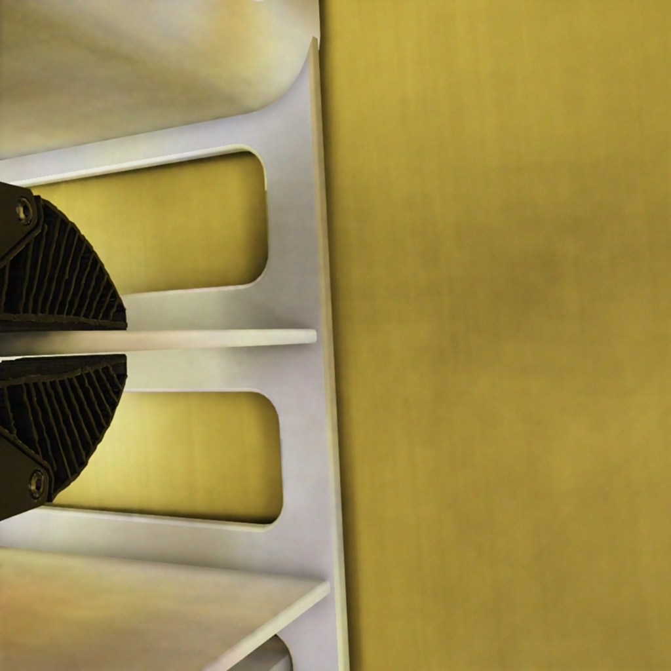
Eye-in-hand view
Which is farther out, the point at (170,343) or the point at (588,438)?
the point at (588,438)

Judging by depth only, is the point at (50,647) nearer to the viewer than the point at (215,103)?
yes

Determine whether the point at (296,315) is positioned at a distance of less than 13 centimetres from the camera.
no

In this picture, how far from the camera is the point at (223,334)?
roughly 21.4 centimetres

What is the direct line distance between the point at (215,103) and the point at (666,551)?
roughly 20.2 centimetres

Tell me the distance between the camera and the point at (666,551).
roughly 23.7 centimetres

In three-dimensional space, how far apart are the point at (588,438) and the point at (296,315)?
roughly 10.3 centimetres

